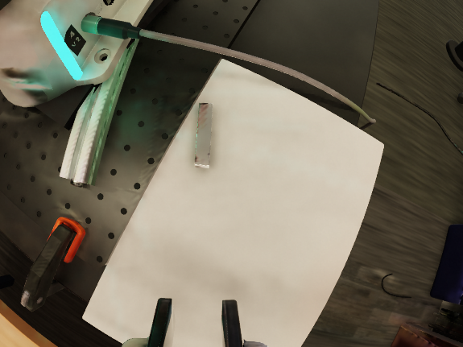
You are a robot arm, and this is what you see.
Is the gripper to the left of the spot at (221, 256) in the image? yes
what's the side-to-side gap from the fingers to the spot at (65, 25) left: 0.104 meters
Tell me which way, left or right, the TCP should go for the spot at (320, 149). right
alignment move for the short bar near (202, 152)? right: 0.000 meters and up: 0.057 meters
For pointing straight at the spot at (65, 25), is the needed shift up or down in the camera frame? up
in the cam frame, jaws up or down toward the spot at (320, 149) up
In the approach direction, what's the distance between the fingertips and the short bar near (202, 152)? 0.116 meters
